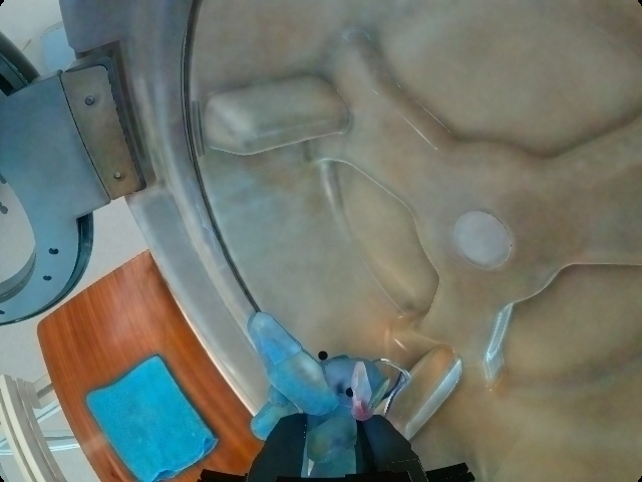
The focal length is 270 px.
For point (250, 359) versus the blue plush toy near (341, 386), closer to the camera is the blue plush toy near (341, 386).
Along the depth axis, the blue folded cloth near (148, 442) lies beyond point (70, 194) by 3.2 inches.
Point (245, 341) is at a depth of 6.9 inches.
